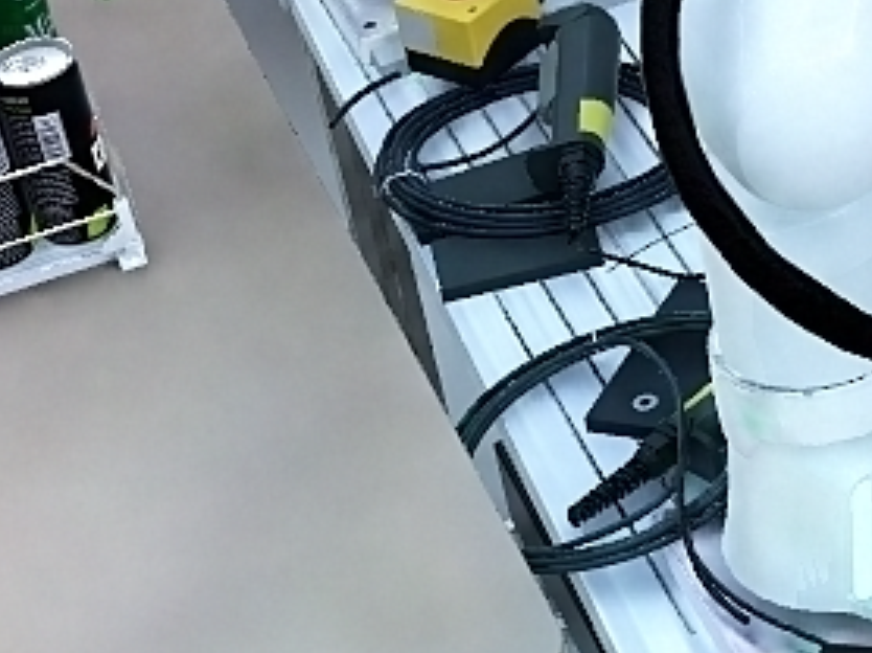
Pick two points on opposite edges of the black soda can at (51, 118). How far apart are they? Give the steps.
Real size ≈ 5.2 cm
Opposite edges: (6, 133), (90, 107)
Size in pixels = √((90 - 6)² + (133 - 107)²) = 88 px
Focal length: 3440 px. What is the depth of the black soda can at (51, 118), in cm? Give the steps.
Depth = focal length · real size / size in pixels = 3440 · 5.2 / 88 = 203.3 cm
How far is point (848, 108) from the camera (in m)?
1.63
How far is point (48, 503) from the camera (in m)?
1.90
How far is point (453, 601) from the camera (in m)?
1.77
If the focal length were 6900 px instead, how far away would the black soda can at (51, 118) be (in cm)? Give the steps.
Depth = focal length · real size / size in pixels = 6900 · 5.2 / 88 = 407.7 cm
